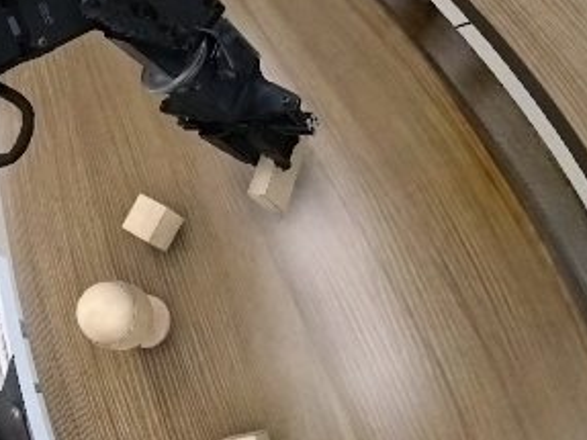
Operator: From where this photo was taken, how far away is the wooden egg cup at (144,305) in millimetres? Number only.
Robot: 298
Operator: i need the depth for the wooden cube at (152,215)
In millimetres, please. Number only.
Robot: 337
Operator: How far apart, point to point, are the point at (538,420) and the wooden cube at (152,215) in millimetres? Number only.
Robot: 312
